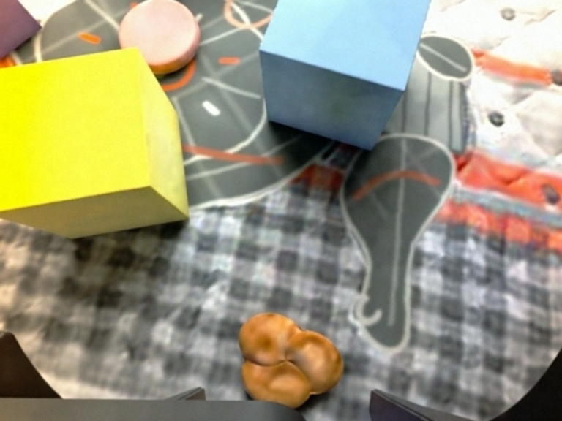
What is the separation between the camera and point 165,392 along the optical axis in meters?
0.17

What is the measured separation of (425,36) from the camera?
0.22 m

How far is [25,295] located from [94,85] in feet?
0.38

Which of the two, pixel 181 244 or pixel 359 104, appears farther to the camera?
pixel 181 244

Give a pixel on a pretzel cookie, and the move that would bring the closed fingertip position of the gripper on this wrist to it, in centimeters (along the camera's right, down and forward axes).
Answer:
[284, 360], offset (-0.1, -0.6, 2.1)

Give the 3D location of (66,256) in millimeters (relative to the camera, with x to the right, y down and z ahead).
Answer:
(-110, 24, 190)

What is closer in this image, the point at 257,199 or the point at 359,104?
the point at 359,104

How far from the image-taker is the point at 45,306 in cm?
18.5

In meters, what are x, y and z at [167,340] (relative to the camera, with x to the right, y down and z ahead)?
(-0.055, 0.063, 0.180)

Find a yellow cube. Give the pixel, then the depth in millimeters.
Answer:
(89, 134), 142 millimeters

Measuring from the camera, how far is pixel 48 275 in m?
0.19

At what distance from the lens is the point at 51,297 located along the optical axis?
18.6 cm

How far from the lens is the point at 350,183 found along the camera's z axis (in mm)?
197

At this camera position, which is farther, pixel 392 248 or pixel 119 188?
pixel 392 248

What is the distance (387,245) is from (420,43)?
12.0cm

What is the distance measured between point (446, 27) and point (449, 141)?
7.1 cm

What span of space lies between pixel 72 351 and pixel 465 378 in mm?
186

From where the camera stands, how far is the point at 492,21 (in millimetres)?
217

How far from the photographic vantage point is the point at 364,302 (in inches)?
7.20
